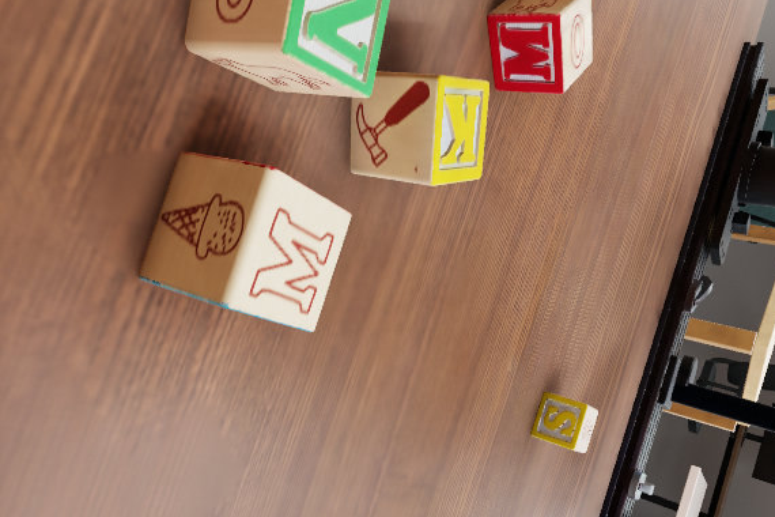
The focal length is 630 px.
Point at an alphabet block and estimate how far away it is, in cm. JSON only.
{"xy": [438, 108], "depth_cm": 17.2}
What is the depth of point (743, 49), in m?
0.712
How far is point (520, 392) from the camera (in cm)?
36.7
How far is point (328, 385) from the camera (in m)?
0.210
